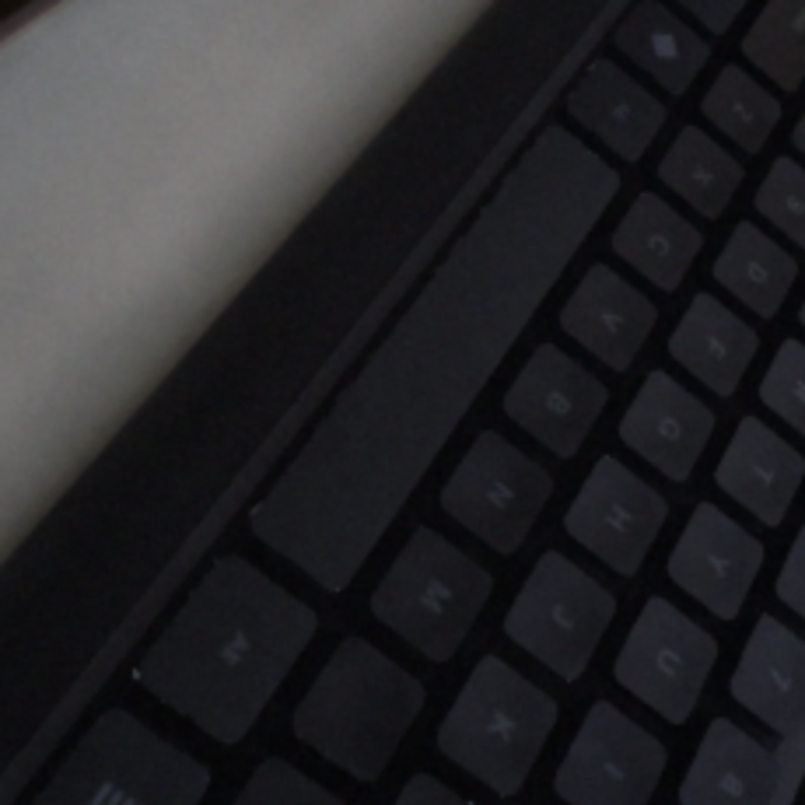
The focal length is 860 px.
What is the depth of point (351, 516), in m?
0.13
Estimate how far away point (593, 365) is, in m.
0.15
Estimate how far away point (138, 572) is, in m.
0.12
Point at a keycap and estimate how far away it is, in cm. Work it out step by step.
Position in the image: (257, 645)
Edges: (175, 609), (278, 685)
Apparent size = sqrt((278 - 175)^2 + (685 - 609)^2) = 128 px
Physical size: about 1.8 cm
Distance from the camera = focal length * physical size / apparent size = 860 * 1.8 / 128 = 12.1 cm
